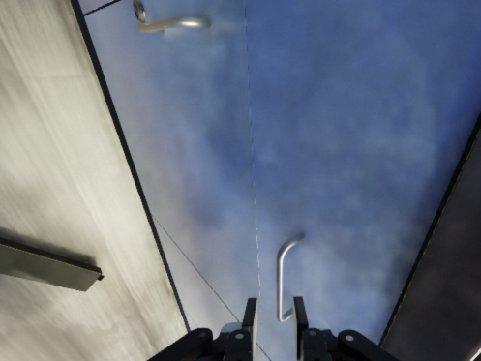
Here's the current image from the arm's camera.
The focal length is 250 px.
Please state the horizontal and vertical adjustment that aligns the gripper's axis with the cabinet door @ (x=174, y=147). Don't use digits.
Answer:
left: one hundred fifty-six millimetres; up: one hundred forty-eight millimetres
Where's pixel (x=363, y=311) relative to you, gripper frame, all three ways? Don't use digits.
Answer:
right: sixty-eight millimetres; down: eight millimetres; forward: fourteen millimetres
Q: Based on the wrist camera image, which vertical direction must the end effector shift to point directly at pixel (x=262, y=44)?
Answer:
up
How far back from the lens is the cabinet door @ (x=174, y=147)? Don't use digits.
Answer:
three hundred seventy-eight millimetres
